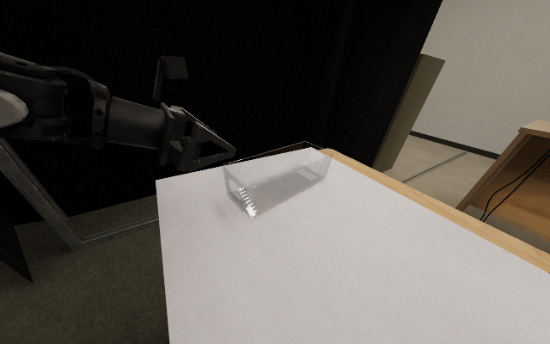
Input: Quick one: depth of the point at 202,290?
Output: Its depth is about 207 mm.
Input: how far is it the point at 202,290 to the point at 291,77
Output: approx 1452 mm
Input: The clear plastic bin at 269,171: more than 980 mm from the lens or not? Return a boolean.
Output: False
